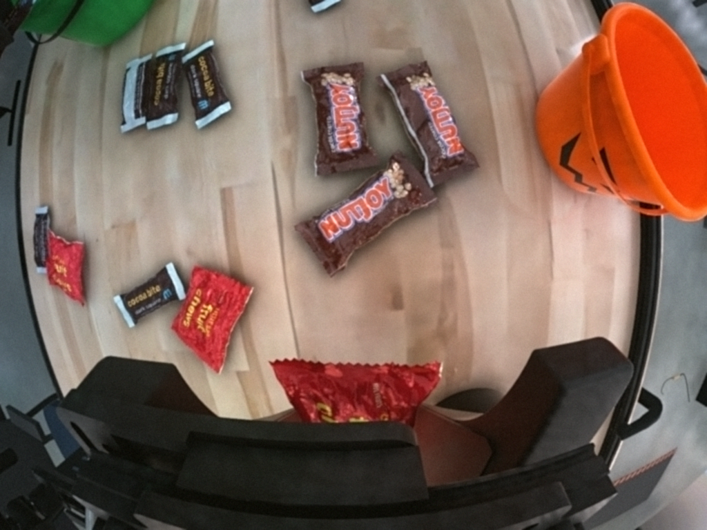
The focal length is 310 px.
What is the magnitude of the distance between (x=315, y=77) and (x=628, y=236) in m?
0.33

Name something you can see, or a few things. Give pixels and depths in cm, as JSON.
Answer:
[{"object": "brown candy bar", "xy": [328, 89], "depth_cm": 19.4}, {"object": "orange pumpkin bucket", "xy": [604, 119], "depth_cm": 12.3}, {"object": "red candy bag", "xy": [380, 389], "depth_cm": 11.8}]

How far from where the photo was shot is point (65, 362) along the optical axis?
25.2cm

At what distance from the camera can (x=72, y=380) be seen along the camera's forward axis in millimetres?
255

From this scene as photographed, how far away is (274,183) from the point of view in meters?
0.22

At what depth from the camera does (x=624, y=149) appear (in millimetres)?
119

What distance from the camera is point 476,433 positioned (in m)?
0.07

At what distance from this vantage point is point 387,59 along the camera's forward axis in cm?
20.8

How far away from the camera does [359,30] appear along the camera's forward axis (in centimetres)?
20.4

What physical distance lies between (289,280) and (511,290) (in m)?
0.18

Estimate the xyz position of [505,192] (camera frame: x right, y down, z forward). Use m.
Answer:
(0.123, -0.059, 0.224)

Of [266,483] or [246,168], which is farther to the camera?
[246,168]

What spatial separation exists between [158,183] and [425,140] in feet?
0.72

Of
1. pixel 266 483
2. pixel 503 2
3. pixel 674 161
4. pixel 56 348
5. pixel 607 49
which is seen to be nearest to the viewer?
pixel 266 483

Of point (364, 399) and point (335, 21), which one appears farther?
point (335, 21)

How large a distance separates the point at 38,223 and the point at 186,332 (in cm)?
23.8

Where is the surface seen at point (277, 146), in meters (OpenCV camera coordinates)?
(-0.058, -0.091, 0.219)

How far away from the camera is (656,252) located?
0.700 ft
